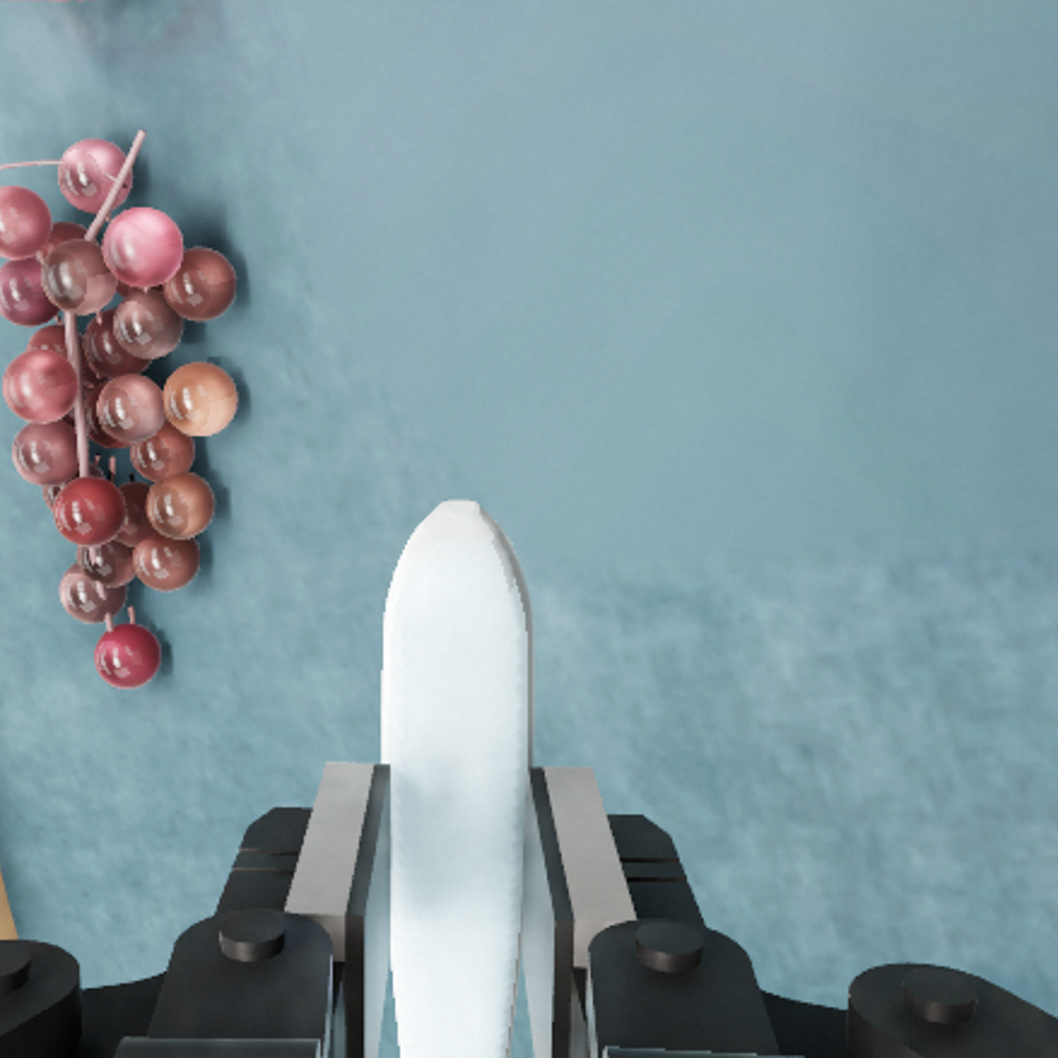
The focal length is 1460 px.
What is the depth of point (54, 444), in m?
0.41
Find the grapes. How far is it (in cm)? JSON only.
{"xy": [59, 449], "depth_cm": 41.1}
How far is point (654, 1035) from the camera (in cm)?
9.8
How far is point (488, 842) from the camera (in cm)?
15.3
